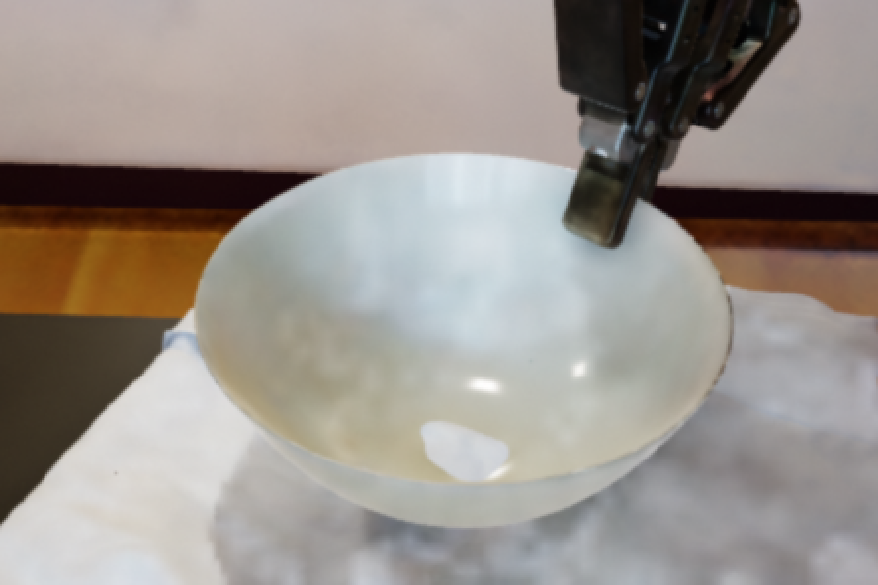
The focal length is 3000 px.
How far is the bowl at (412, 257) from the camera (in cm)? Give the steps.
Real span: about 16.4 cm
Edge pixels: (196, 340), (731, 340)
Span in pixels = 731 - 196 = 535 px
Depth = focal length * real span / span in pixels = 3000 * 16.4 / 535 = 92.0 cm
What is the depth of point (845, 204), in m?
2.55
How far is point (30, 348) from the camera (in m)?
1.07
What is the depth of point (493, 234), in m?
0.99
